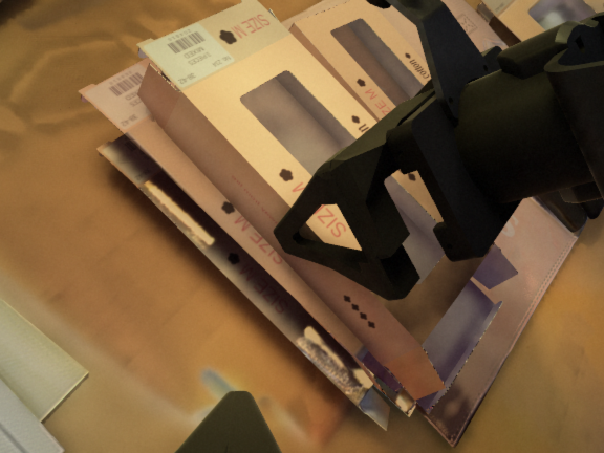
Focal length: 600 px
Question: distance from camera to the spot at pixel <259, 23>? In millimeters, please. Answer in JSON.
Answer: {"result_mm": 355}

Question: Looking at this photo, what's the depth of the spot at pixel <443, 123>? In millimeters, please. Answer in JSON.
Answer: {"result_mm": 252}

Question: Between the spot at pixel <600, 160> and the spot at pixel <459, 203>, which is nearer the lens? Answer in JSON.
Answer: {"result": "spot at pixel <600, 160>"}

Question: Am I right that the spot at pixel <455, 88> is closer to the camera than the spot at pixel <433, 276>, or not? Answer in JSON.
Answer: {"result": true}

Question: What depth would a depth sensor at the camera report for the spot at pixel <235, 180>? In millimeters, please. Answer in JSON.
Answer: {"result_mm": 313}

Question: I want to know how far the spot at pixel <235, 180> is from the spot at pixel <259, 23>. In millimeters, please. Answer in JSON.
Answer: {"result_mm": 106}

